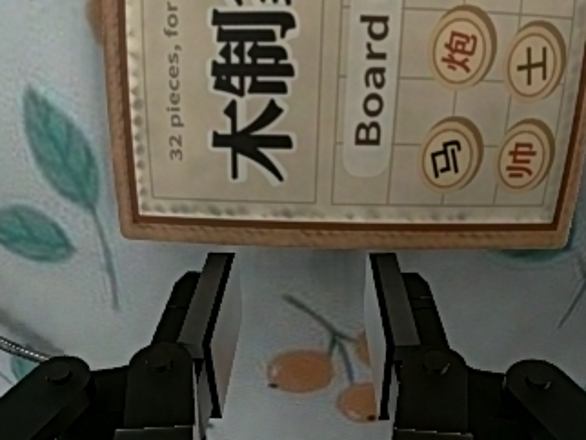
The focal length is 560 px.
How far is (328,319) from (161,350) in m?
0.078

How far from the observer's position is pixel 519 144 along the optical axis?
4.58 inches

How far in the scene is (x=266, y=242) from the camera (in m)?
0.130

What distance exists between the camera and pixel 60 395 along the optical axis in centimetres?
9.0

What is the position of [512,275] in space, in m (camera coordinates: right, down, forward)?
(0.066, 0.018, 0.160)

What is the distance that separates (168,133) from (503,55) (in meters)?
0.074

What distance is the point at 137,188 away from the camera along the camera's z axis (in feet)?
0.411

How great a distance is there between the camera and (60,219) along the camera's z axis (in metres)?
0.157

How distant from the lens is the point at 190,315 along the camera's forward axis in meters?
0.113

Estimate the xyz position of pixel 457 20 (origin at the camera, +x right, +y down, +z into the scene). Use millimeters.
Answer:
(34, -40, 105)

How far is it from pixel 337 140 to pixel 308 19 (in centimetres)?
2.7

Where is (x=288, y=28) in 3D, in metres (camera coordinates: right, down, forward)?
(-0.001, -0.039, 0.107)

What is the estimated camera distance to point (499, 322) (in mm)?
169

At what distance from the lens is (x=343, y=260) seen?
0.158 meters

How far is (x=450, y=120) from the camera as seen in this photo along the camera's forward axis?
0.115 meters
